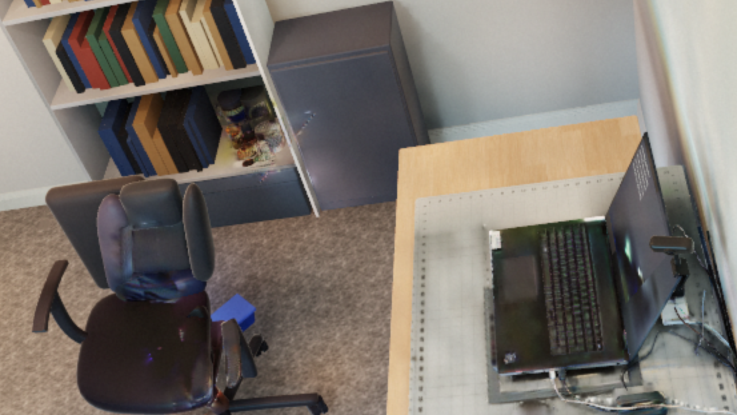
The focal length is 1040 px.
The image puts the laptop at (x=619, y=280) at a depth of 2.24 metres.
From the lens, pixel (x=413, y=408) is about 2.16 metres away.
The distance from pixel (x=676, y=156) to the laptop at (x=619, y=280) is 0.72 metres.
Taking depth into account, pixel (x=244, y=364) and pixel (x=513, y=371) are 0.84 metres apart.
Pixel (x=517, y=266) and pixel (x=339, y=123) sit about 1.42 metres from each other.
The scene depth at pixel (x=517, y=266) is 2.34 metres.
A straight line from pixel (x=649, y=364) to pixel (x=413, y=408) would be 0.48 metres long.
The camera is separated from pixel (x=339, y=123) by 3.62 metres.
